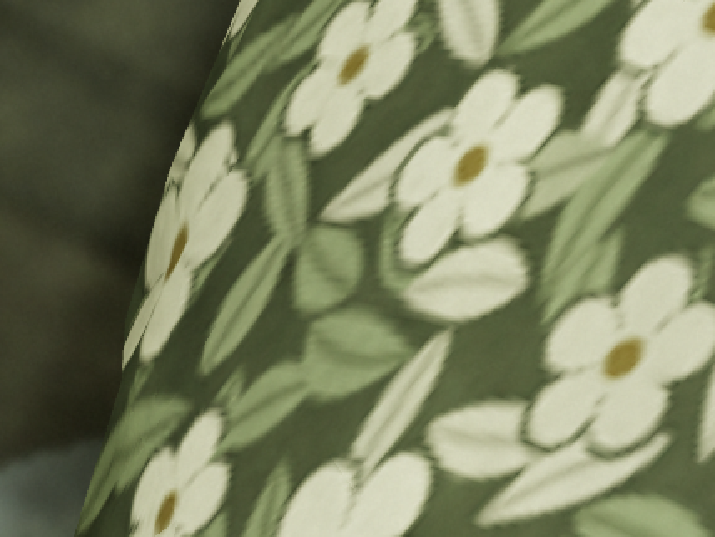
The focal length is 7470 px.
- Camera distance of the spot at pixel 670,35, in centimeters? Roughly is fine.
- About 39 cm.
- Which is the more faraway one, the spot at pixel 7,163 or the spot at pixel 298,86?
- The spot at pixel 7,163.
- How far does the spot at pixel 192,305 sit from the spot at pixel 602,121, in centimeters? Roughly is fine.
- About 3 cm.
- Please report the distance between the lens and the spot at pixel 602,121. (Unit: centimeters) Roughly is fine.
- About 39 cm.
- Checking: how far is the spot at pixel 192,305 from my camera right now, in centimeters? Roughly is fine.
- About 42 cm.
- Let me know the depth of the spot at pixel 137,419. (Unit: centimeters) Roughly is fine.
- About 42 cm.
